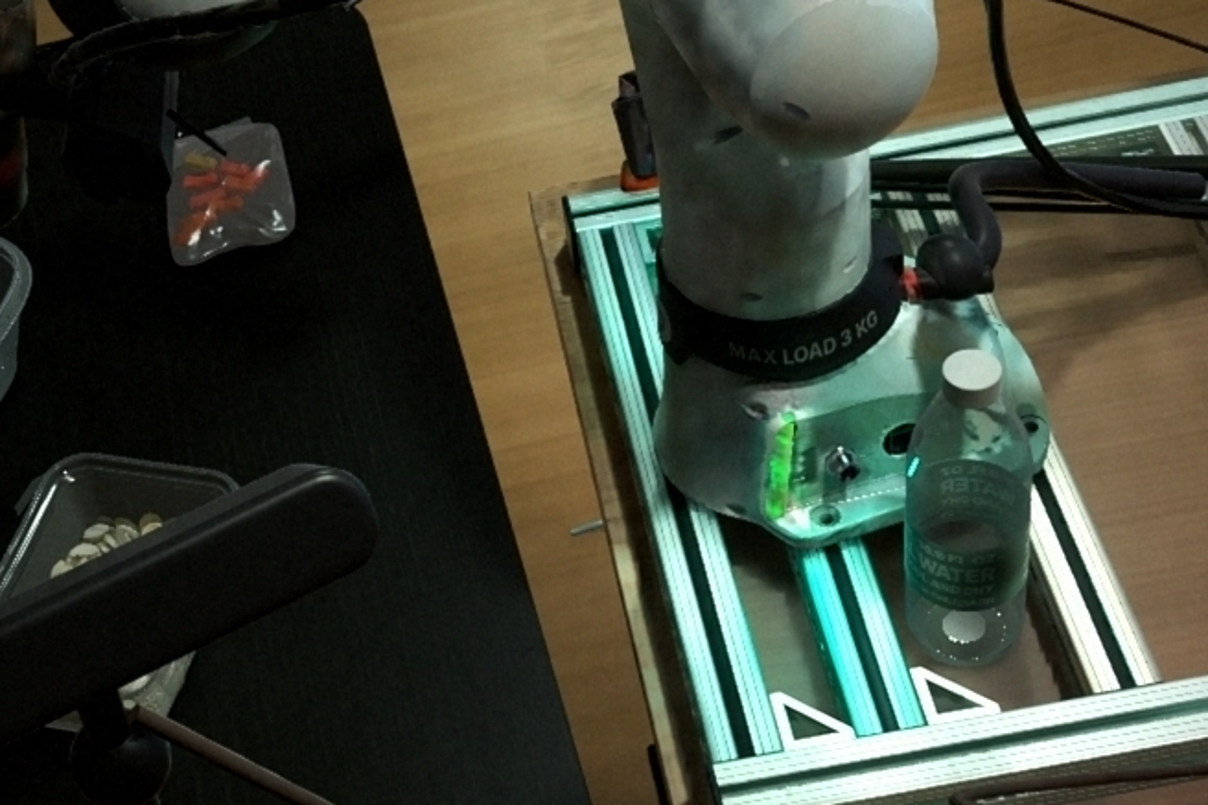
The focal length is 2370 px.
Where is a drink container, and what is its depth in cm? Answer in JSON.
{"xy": [960, 492], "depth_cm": 119.3}
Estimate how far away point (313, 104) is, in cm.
183.0
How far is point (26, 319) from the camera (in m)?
1.70
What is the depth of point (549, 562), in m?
2.39
